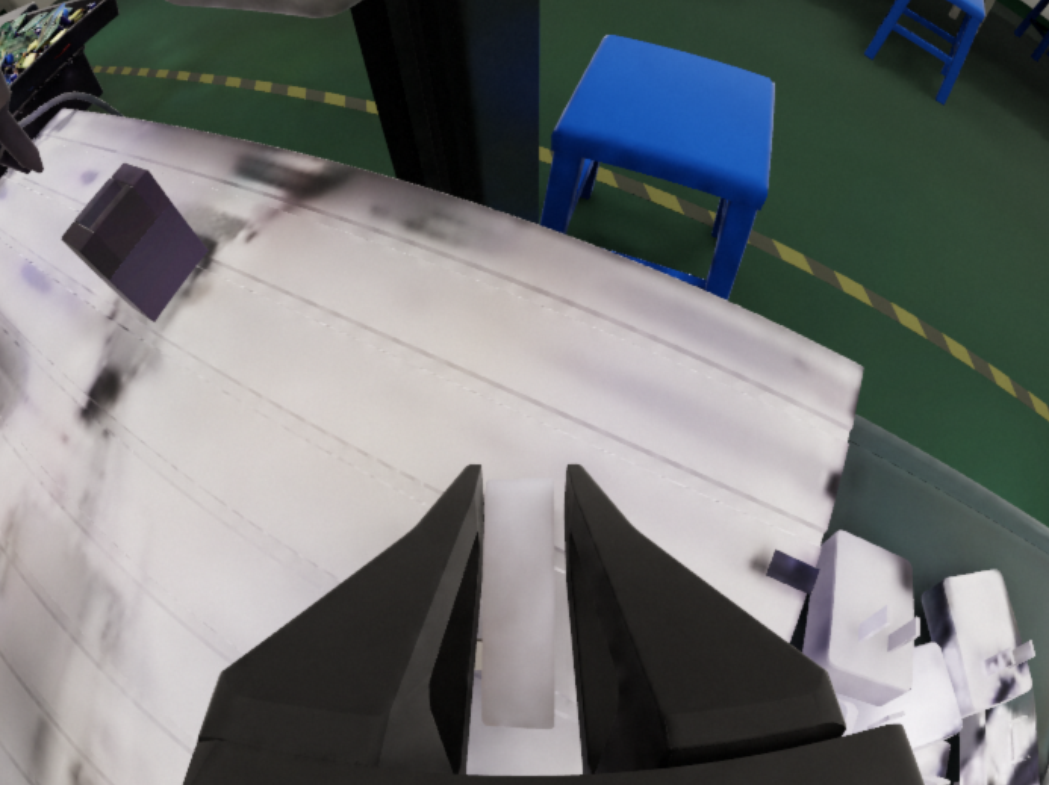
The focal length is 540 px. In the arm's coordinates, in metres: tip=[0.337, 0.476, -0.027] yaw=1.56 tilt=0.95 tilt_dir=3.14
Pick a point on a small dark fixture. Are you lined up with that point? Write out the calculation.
Small dark fixture: pixel (130, 207)
Going straight down, the gripper lands at: (526, 510)
Gap right in the image ~ -0.134 m
Gap up in the image ~ 0.088 m
Image right, in the arm's axes = (cos(yaw), sin(yaw)) = (cos(1.56), sin(1.56)) = (0.011, 1.000)
Image up, in the arm's axes = (-sin(yaw), cos(yaw)) = (-1.000, 0.011)
Move = gap right * image right + gap up * image up = -0.134 * (0.011, 1.000) + 0.088 * (-1.000, 0.011) = (-0.089, -0.133) m
Target = tip + move = (0.337, 0.476) + (-0.089, -0.133) = (0.248, 0.343) m
Distance to move = sqrt((-0.089)**2 + (-0.133)**2) = 0.160 m
Lined up (within 0.02 m)? 0.160 >= 0.02, so no
